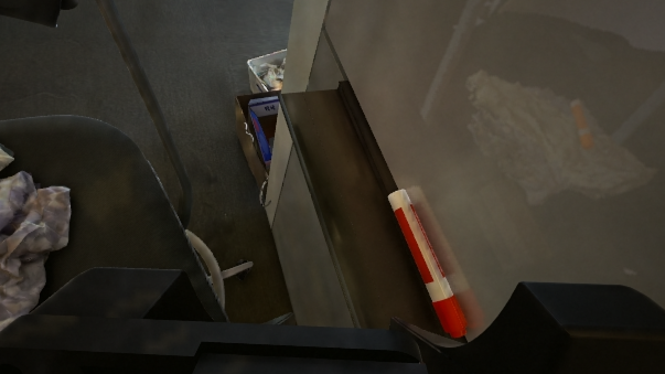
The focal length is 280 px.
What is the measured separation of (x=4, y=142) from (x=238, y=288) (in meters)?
0.792

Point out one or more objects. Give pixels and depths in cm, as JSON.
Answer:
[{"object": "cardboard box", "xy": [243, 105], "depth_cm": 110.4}, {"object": "red marker", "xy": [400, 204], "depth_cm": 24.0}]

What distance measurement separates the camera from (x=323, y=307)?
1.985ft

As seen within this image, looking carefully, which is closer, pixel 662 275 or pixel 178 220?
pixel 662 275

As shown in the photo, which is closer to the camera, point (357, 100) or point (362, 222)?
point (362, 222)

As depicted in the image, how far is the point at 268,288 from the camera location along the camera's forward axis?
1.037m

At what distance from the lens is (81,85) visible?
3.820ft

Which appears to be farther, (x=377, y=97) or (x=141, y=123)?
(x=141, y=123)

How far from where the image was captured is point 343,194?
26.1 cm

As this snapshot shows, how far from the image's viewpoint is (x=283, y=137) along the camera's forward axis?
625 millimetres

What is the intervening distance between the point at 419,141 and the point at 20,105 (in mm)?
1566

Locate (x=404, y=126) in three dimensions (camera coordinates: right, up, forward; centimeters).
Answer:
(6.1, 5.1, 23.6)

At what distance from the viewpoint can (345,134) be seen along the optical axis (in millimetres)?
292

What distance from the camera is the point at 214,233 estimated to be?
1.065 m

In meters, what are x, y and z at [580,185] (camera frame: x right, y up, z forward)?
(0.114, 0.001, 0.130)

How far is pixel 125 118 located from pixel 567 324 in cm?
147.0

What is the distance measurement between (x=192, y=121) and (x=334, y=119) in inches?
45.21

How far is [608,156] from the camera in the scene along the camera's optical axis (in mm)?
119
